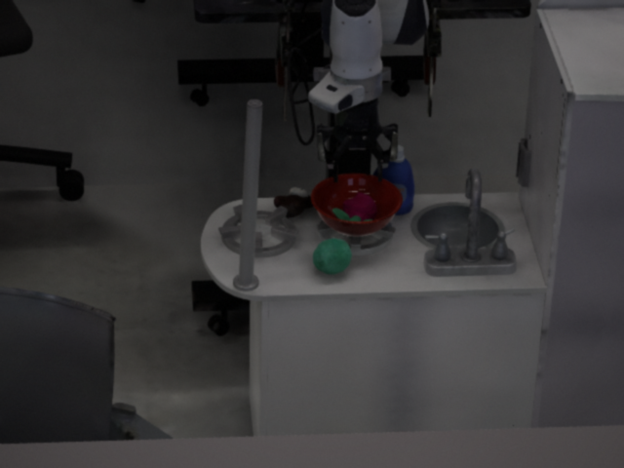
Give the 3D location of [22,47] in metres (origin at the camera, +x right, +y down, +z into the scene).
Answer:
(-0.578, -0.374, 4.298)

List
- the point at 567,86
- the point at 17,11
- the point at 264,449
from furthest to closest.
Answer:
the point at 17,11 → the point at 567,86 → the point at 264,449

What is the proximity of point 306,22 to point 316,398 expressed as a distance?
1398 mm

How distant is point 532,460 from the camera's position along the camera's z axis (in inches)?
90.56

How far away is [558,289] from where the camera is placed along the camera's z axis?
366.0 centimetres

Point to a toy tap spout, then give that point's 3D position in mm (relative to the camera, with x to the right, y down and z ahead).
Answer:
(471, 179), at (270, -92, 3636)

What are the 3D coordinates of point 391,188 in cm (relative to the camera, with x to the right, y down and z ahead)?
(13.9, -7.9, 376.4)

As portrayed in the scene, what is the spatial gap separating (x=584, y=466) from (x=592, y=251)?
135.6 centimetres

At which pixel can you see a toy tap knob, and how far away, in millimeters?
(443,244), 3664 millimeters

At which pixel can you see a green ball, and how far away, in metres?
[335,254], 3.632 metres

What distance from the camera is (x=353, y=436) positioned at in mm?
2327

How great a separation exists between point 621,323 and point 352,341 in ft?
1.530

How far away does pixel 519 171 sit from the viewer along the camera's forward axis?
12.443ft

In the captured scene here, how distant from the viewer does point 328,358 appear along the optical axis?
3.707 metres

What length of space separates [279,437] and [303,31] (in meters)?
2.698

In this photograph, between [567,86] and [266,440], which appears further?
[567,86]

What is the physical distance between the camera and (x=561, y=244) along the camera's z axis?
3608 millimetres

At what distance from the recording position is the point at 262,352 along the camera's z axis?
3.688 m

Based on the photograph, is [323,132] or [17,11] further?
[17,11]

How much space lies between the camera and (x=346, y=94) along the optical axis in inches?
141.19
